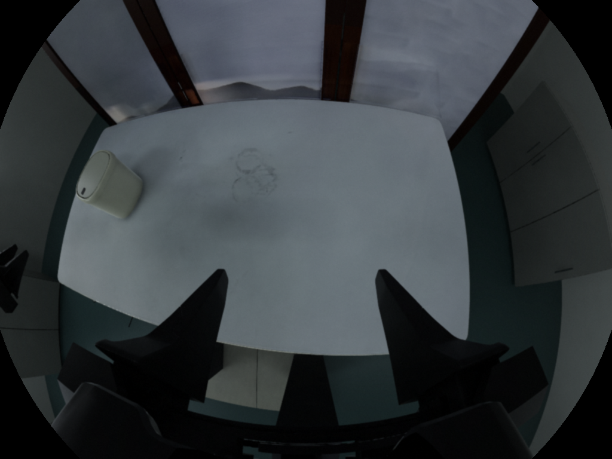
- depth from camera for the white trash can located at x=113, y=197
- 0.362 metres
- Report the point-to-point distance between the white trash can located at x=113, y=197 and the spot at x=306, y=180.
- 0.443 metres
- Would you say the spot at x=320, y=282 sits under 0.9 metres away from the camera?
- Yes
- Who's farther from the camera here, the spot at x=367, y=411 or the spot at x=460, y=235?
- The spot at x=367, y=411
